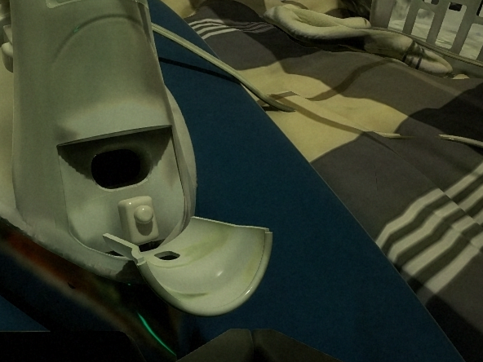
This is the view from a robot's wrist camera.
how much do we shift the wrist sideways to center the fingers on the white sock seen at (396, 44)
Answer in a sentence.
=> It's 17 centimeters to the right.
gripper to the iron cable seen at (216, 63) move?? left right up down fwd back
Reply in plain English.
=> 1 centimeter to the left, 11 centimeters up and 22 centimeters forward, gripper frame.
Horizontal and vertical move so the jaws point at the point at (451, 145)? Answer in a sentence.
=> 15 centimeters to the right and 5 centimeters up should do it.
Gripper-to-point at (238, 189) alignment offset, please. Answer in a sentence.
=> Move 0 centimeters to the left and 3 centimeters up to align with the point at (238, 189).
